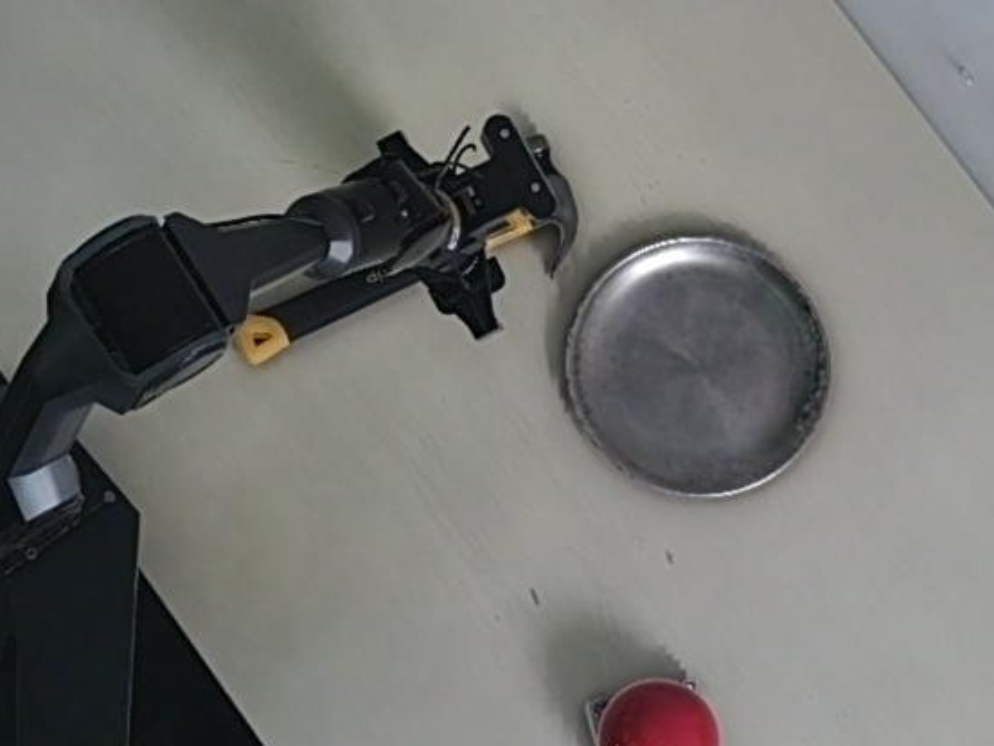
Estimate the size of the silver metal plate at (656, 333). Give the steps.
True size ≈ 20.3 cm
Edge pixels: (566, 366), (830, 366)
Size in pixels = 830 − 566 = 264 px
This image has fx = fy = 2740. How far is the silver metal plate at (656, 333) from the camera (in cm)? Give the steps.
Depth = focal length × true size / size in pixels = 2740 × 20.3 / 264 = 210.7 cm
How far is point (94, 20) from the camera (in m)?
2.115
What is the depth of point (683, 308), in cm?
210.8
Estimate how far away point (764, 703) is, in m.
2.056
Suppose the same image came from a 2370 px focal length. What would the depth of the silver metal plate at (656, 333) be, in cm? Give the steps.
Depth = focal length × true size / size in pixels = 2370 × 20.3 / 264 = 182.2 cm
